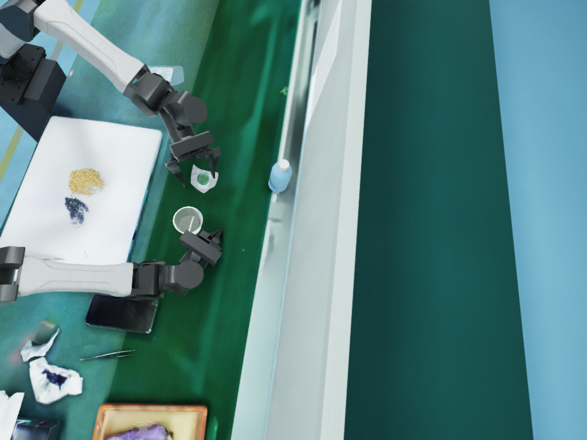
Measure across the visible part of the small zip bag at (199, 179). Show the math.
True span ≈ 7.1 cm
Edges: (190, 176), (215, 184)
Span in the image = √((215 - 190)² + (184 - 176)²) = 26 px
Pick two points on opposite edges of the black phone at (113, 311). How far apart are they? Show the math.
True span ≈ 15.1 cm
Edges: (88, 308), (155, 316)
Span in the image = √((155 - 88)² + (316 - 308)²) = 67 px
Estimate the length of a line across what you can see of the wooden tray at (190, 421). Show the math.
True span ≈ 22.9 cm
Edges: (95, 421), (206, 421)
Span in the image = 206 - 95 = 111 px
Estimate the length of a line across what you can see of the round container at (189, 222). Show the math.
True span ≈ 7.4 cm
Edges: (173, 218), (202, 221)
Span in the image = √((202 - 173)² + (221 - 218)²) = 29 px
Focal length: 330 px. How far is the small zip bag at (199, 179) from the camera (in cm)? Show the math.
Distance from the camera = focal length · true span / span in the image = 330 · 7.1 / 26 = 90.1 cm
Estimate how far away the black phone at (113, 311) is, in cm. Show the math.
Distance from the camera = focal length · true span / span in the image = 330 · 15.1 / 67 = 74.4 cm
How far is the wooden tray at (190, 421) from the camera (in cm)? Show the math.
Distance from the camera = focal length · true span / span in the image = 330 · 22.9 / 111 = 68.1 cm
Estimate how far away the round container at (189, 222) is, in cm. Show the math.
Distance from the camera = focal length · true span / span in the image = 330 · 7.4 / 29 = 84.2 cm
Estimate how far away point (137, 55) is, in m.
1.015
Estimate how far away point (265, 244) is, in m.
0.900
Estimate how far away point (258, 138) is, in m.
1.006
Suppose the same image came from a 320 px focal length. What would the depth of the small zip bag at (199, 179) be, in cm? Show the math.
Distance from the camera = focal length · true span / span in the image = 320 · 7.1 / 26 = 87.4 cm
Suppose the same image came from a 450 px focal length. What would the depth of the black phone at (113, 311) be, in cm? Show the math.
Distance from the camera = focal length · true span / span in the image = 450 · 15.1 / 67 = 101.4 cm
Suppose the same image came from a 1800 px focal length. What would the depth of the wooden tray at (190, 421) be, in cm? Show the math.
Distance from the camera = focal length · true span / span in the image = 1800 · 22.9 / 111 = 371.4 cm
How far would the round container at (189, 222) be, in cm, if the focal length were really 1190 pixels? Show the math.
Distance from the camera = focal length · true span / span in the image = 1190 · 7.4 / 29 = 303.7 cm
